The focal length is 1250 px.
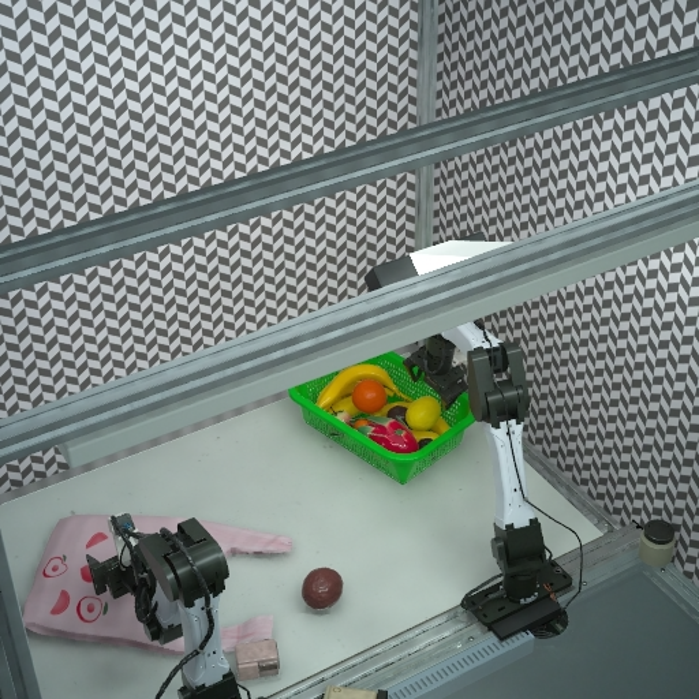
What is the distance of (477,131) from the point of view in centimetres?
126.2

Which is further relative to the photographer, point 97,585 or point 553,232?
point 97,585

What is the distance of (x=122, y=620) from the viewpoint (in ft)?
7.289

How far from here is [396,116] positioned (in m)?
2.590

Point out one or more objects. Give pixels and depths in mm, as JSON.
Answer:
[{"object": "orange fake orange", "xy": [372, 399], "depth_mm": 2625}, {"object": "pink small box", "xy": [254, 661], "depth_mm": 2137}, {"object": "yellow fake fruit", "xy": [417, 415], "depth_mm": 2585}, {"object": "dark reddish-brown fruit", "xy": [318, 595], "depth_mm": 2232}, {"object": "beige jar", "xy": [654, 552], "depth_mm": 2328}]

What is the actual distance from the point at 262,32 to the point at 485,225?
0.610m

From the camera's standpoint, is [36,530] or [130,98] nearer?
[130,98]

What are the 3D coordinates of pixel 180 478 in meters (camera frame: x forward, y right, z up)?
(2.569, -0.346, -0.265)

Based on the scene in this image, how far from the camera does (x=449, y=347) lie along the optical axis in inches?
94.31

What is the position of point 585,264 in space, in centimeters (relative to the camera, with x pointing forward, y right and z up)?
(144.2, 27.1, 9.8)

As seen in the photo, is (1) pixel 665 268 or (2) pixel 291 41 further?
(2) pixel 291 41

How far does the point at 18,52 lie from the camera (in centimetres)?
209.9

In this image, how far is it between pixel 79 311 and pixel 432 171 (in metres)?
0.801

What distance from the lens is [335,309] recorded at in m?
1.316

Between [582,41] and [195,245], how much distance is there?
854 mm

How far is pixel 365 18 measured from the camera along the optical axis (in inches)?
95.42

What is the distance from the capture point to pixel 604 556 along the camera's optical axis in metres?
2.385

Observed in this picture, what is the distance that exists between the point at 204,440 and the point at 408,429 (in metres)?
0.442
